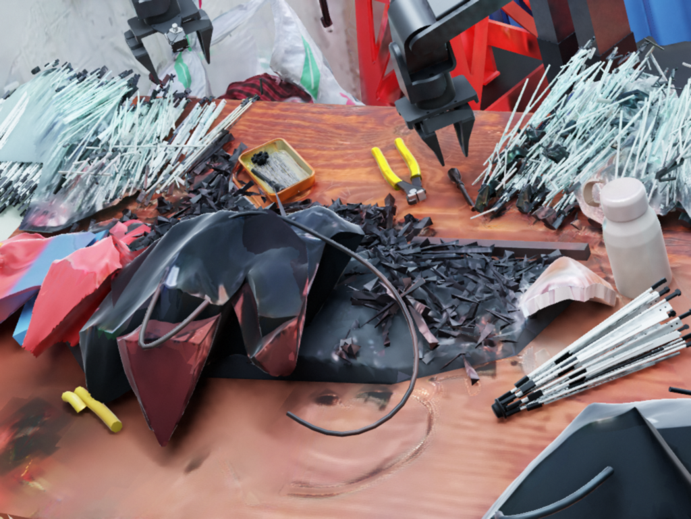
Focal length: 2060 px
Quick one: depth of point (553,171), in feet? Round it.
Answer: about 9 feet
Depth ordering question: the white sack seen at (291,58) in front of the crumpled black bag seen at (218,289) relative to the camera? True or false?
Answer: false
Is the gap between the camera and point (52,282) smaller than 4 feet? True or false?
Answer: false
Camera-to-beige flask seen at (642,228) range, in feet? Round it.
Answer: about 8 feet
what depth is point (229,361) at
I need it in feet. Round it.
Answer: about 9 feet
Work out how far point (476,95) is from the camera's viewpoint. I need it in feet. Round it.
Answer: about 9 feet
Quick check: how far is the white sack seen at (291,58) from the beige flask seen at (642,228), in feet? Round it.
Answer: about 4 feet
